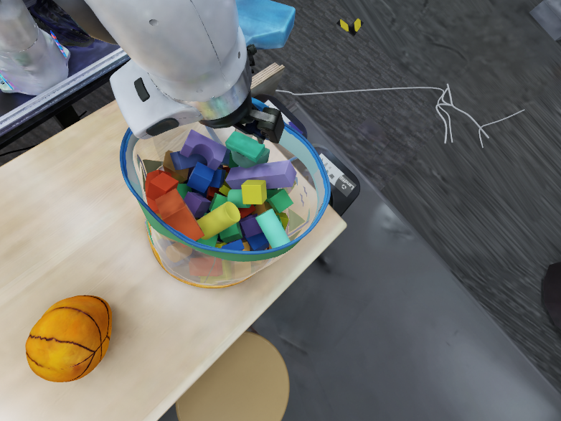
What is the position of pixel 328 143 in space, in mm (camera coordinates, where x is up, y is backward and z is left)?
(411, -2029, -294)

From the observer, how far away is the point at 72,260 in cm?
69.4

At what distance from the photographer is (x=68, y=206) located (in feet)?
2.353

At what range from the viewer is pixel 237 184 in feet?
2.144

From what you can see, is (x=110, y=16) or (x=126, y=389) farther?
(x=126, y=389)

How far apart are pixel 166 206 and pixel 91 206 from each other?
293mm

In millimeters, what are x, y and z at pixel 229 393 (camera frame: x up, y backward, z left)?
(-529, -988, 144)

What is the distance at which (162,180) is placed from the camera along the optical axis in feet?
1.910

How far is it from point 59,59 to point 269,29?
0.773 metres

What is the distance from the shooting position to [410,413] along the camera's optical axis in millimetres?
1761

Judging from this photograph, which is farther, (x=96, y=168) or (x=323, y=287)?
(x=323, y=287)

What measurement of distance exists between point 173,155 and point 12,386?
50.5 cm

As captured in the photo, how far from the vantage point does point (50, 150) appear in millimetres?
736

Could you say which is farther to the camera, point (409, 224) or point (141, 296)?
point (409, 224)

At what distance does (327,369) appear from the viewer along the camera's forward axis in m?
1.713

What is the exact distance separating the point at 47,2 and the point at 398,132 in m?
1.889

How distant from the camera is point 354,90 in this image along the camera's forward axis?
215.9 centimetres
